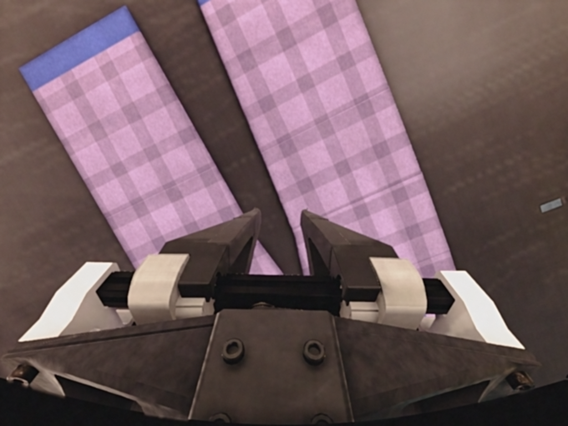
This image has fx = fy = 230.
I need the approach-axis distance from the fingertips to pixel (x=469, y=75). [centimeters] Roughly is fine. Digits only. 11
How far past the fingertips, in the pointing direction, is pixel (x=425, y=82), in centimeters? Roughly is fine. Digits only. 11
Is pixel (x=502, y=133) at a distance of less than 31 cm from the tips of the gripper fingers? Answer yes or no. yes
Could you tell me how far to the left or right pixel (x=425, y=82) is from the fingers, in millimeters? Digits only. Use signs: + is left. -133
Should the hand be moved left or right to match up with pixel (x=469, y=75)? right
